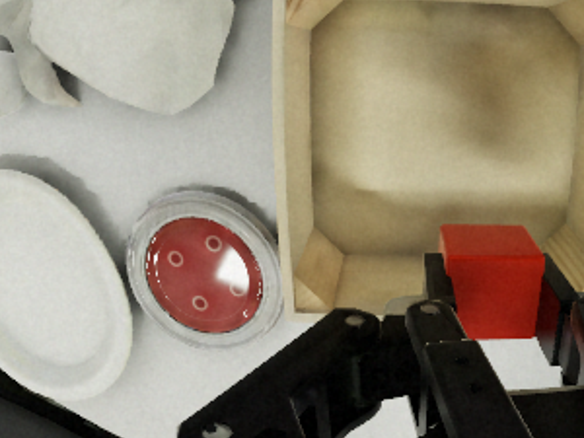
Q: Looking at this photo, what's the depth of the surface at [446, 102] (cm)? Format: JSON
A: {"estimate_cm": 22.2}
Q: Give the depth of the red cube at pixel [491, 279] relative to the camera. In cm, please. Format: JSON
A: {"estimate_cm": 14.2}
Q: How far back from the lens is the white tissue at pixel [117, 22] (cm)? Format: JSON
A: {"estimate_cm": 21.0}
